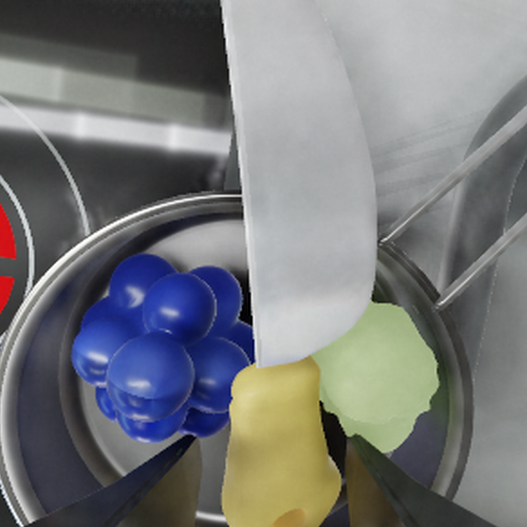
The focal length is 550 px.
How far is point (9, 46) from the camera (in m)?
0.130
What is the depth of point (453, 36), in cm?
13.3
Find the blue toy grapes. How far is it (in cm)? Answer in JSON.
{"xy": [174, 351], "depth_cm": 10.8}
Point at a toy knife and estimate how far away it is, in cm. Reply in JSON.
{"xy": [286, 33], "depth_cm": 8.1}
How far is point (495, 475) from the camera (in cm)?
21.6
